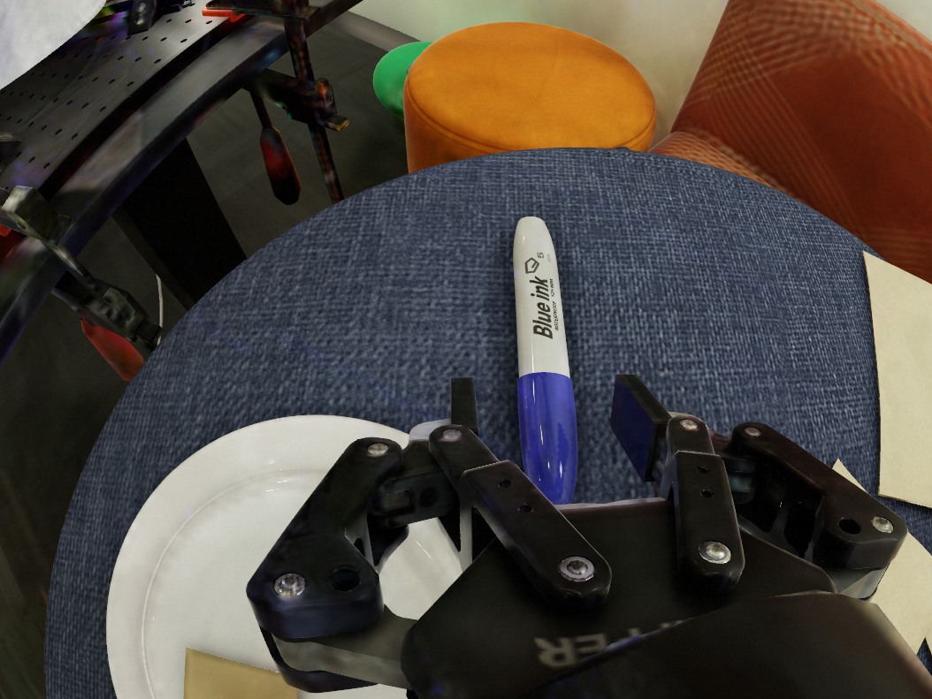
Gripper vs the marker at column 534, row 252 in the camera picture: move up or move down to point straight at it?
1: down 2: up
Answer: 2
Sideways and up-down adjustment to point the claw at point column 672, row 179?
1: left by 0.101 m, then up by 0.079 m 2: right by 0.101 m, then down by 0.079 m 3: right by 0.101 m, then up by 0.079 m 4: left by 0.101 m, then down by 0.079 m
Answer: 3
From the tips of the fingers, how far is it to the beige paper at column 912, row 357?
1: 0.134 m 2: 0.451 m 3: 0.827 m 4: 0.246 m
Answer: 4
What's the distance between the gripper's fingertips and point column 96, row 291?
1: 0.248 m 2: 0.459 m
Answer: 1
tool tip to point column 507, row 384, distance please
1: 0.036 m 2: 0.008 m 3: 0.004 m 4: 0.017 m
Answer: 1
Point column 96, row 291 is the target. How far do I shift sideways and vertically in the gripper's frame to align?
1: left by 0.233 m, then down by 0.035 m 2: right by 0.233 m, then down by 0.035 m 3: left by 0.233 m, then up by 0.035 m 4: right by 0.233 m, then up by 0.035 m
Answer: 3
